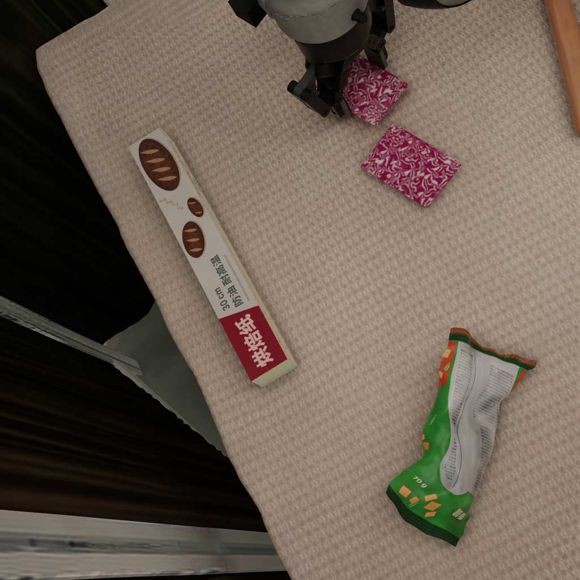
true width of the playing card seen at (429, 172): 58mm
